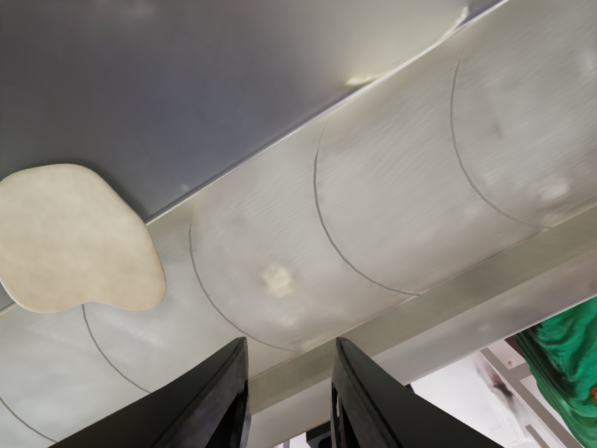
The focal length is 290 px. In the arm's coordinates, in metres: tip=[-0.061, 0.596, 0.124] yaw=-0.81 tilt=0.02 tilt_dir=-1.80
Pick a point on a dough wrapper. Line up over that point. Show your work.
Dough wrapper: at (73, 251)
Where the gripper would land: (292, 235)
Gap right in the image ≈ -0.132 m
Gap up in the image ≈ 0.000 m
Image right, in the arm's axes = (cos(yaw), sin(yaw)) = (cos(-0.81), sin(-0.81)) = (0.689, -0.724)
Image up, in the arm's axes = (-sin(yaw), cos(yaw)) = (0.724, 0.689)
Move = gap right × image right + gap up × image up = -0.132 × (0.689, -0.724) + 0.000 × (0.724, 0.689) = (-0.091, 0.096) m
Goal = tip + move = (-0.061, 0.596) + (-0.091, 0.096) = (-0.152, 0.692) m
Length of the move = √((-0.091)² + 0.096²) = 0.132 m
Lined up before moving (within 0.02 m)? 0.132 ≥ 0.02, so no
